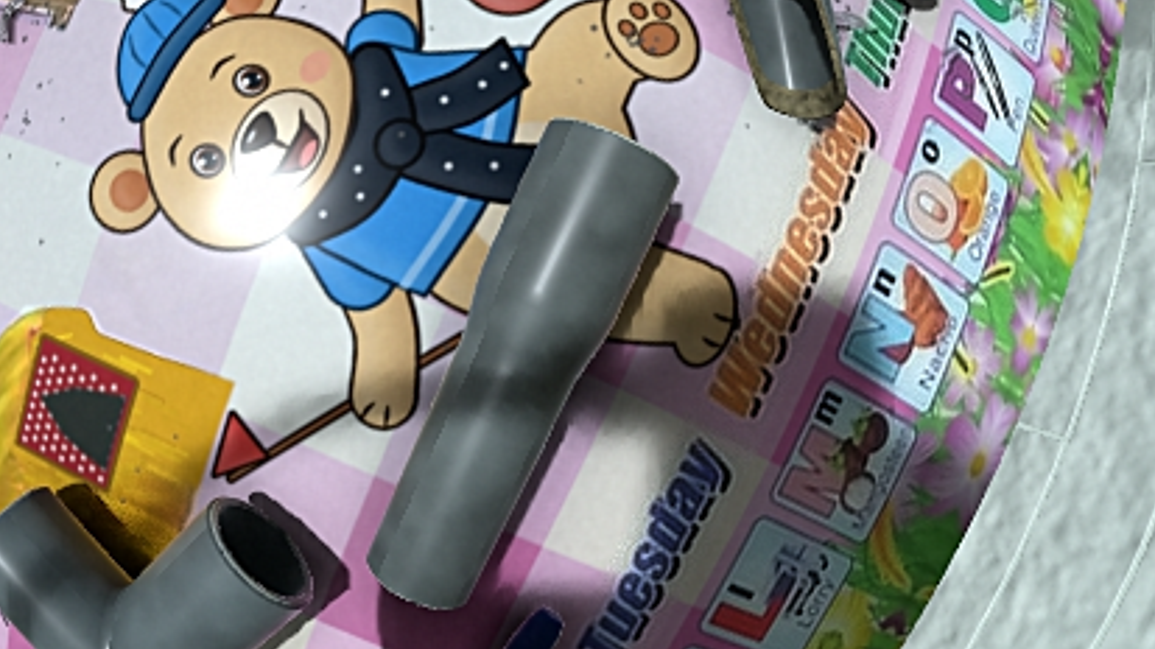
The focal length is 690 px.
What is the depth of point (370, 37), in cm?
12.0
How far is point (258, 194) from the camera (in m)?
0.126
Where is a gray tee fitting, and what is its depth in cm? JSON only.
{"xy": [51, 602], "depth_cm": 11.5}
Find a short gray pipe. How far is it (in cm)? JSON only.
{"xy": [538, 309], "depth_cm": 10.7}
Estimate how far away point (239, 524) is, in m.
0.134
